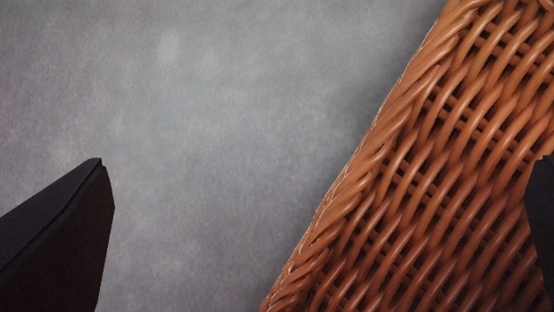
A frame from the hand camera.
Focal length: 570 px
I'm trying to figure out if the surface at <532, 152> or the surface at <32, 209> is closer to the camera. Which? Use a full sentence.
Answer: In the depth comparison of the surface at <532, 152> and the surface at <32, 209>, the closer one is the surface at <32, 209>.
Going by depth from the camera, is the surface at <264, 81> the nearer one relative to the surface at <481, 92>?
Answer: No.
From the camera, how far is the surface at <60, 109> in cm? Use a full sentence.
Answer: The camera is separated from the surface at <60, 109> by 37.3 centimeters.
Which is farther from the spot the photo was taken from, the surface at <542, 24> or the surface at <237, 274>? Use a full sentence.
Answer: For the surface at <542, 24> versus the surface at <237, 274>, the deeper object is the surface at <237, 274>.
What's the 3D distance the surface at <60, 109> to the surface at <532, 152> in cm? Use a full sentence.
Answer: The distance of the surface at <60, 109> from the surface at <532, 152> is about 30.7 centimeters.
